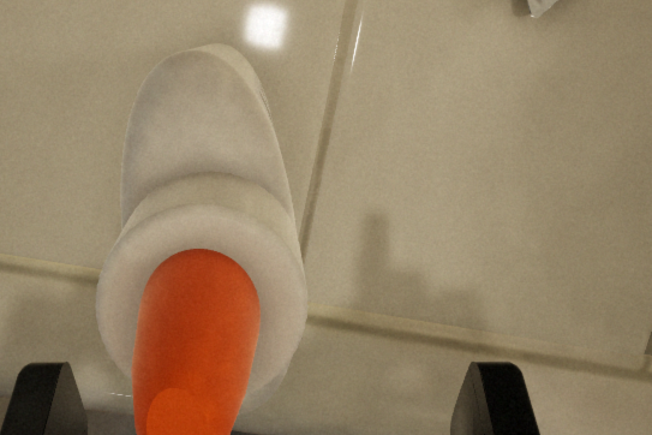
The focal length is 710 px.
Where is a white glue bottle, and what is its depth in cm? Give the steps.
Position in the image: (197, 89)
Edges: (124, 135), (277, 137)
Size in pixels = √((277 − 124)² + (137 − 135)²) = 153 px
True size ≈ 2.2 cm
Distance = focal length × true size ÷ size in pixels = 710 × 2.2 ÷ 153 = 10.2 cm
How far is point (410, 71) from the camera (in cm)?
19.6
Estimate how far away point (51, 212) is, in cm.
20.3
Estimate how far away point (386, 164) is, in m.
0.202
